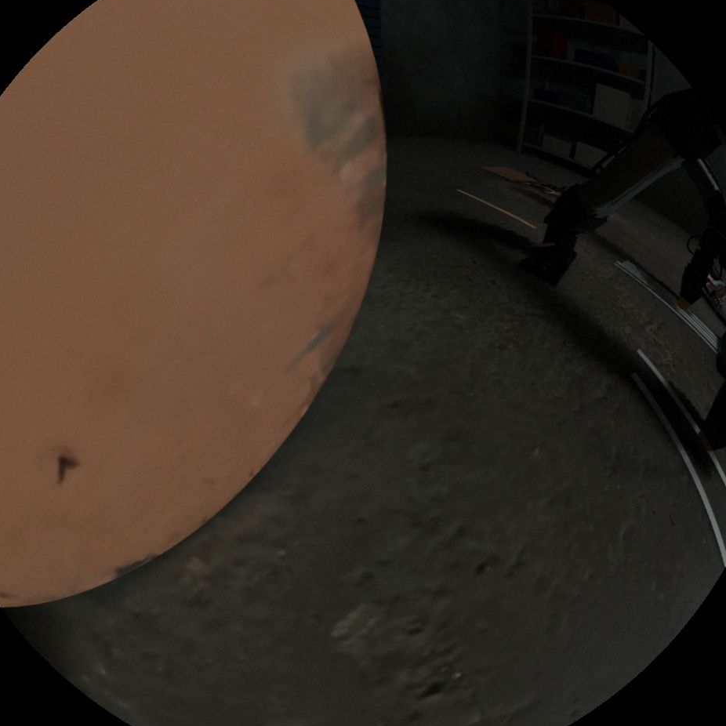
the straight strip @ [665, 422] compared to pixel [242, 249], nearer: pixel [242, 249]
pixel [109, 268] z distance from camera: 70 millimetres
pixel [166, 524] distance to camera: 155 millimetres
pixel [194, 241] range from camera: 91 millimetres
